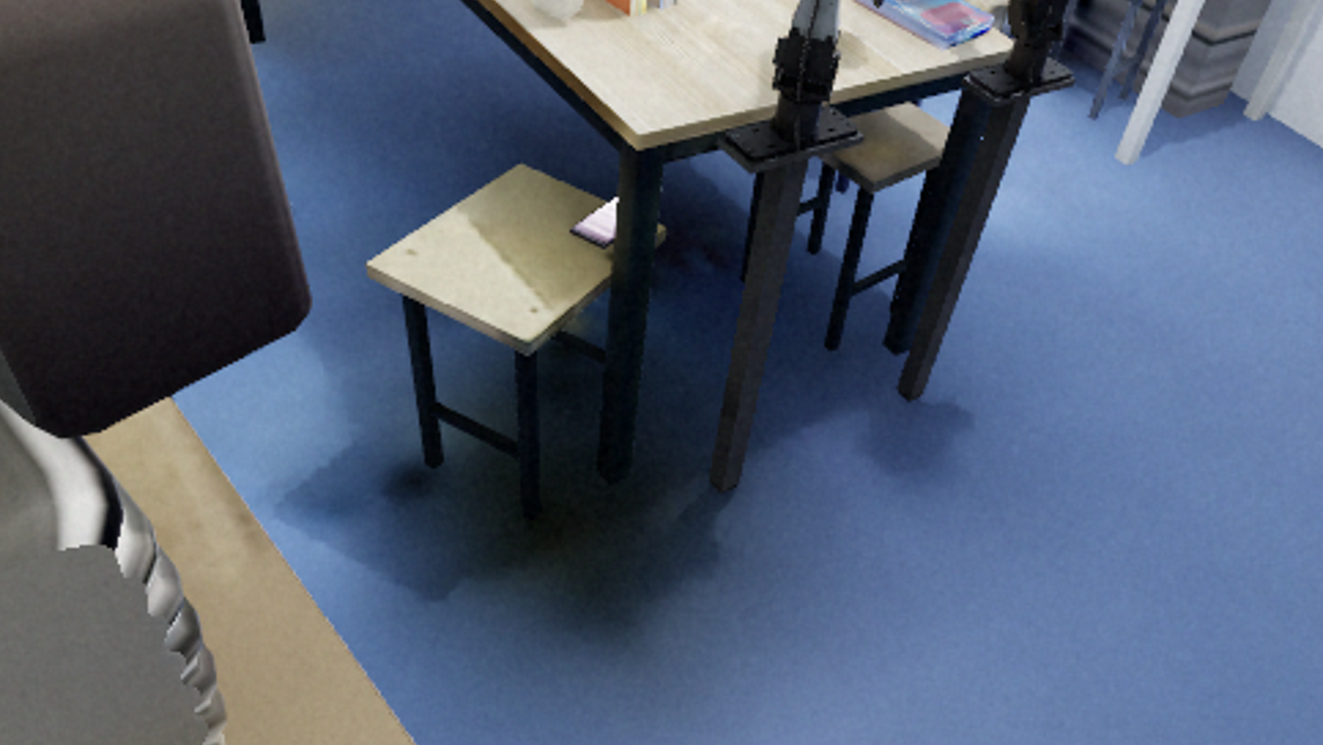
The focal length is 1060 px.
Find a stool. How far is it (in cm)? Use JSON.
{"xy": [475, 267], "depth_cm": 166.0}
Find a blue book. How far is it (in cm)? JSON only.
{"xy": [946, 23], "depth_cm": 185.1}
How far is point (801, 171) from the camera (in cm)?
154.7
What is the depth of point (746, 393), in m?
1.84
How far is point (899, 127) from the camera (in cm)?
218.5
